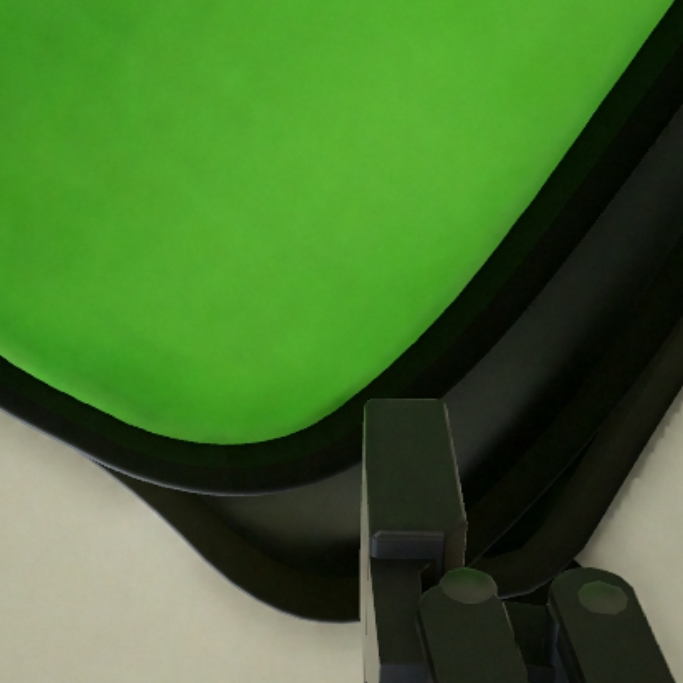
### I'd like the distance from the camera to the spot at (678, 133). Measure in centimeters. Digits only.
18.9

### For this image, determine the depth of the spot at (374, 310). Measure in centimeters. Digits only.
20.5

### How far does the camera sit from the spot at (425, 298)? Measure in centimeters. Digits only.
20.2

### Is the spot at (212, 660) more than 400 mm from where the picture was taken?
No

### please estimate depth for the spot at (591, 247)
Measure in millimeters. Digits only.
195

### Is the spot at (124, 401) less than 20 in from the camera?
Yes

